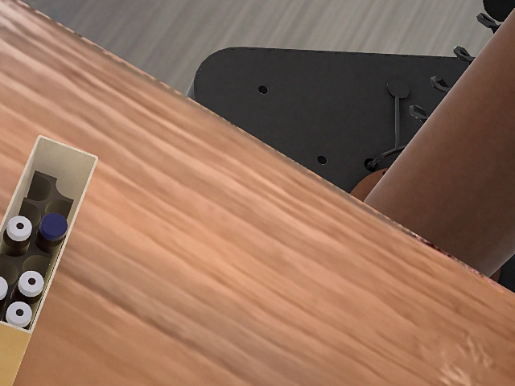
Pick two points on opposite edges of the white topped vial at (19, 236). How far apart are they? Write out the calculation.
Physical size ≈ 1.3 cm
Edge pixels: (3, 232), (30, 240)
Size in pixels = √((30 - 3)² + (240 - 232)²) = 28 px
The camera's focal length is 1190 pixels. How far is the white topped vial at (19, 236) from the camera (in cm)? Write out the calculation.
Distance from the camera = focal length × physical size / size in pixels = 1190 × 1.3 / 28 = 55.2 cm
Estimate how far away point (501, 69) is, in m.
1.015
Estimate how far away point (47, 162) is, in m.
0.591
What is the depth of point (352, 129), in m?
1.374
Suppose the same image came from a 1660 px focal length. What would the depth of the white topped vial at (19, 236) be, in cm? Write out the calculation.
Distance from the camera = focal length × physical size / size in pixels = 1660 × 1.3 / 28 = 77.1 cm
